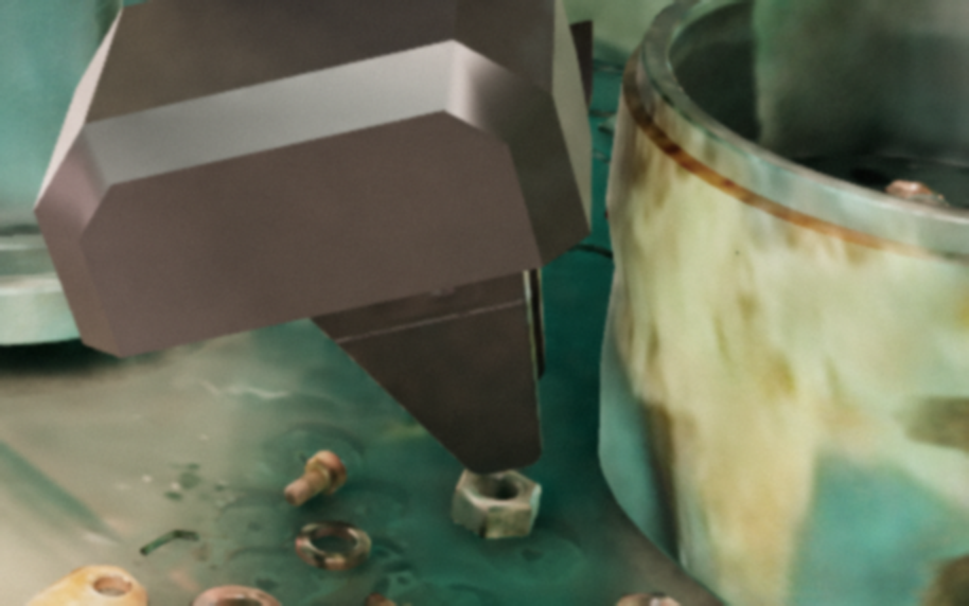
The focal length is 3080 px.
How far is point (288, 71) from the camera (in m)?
0.35
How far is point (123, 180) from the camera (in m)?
0.35
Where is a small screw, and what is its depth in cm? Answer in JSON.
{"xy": [305, 487], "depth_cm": 47.1}
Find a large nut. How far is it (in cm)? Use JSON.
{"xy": [508, 502], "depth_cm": 46.9}
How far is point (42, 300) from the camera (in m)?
0.49
